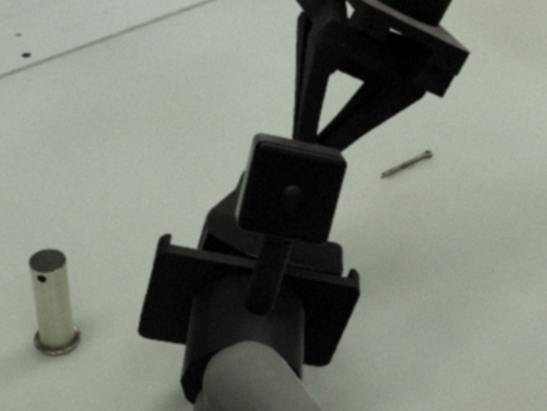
As far as I can tell, the wide silver metal pin seen at 46,340 is 23 inches from the camera.
The camera depth at the spot at 254,299 is 18 inches.
The range from the camera to the spot at 541,291 is 25 inches.
The distance from the camera to the spot at 109,147 is 29 inches.
Going straight from the wide silver metal pin seen at 46,340 to the spot at 109,147 covers 8 inches.
The spot at 254,299 and the spot at 541,291 sit about 10 inches from each other.
The spot at 109,220 is at a depth of 27 inches.
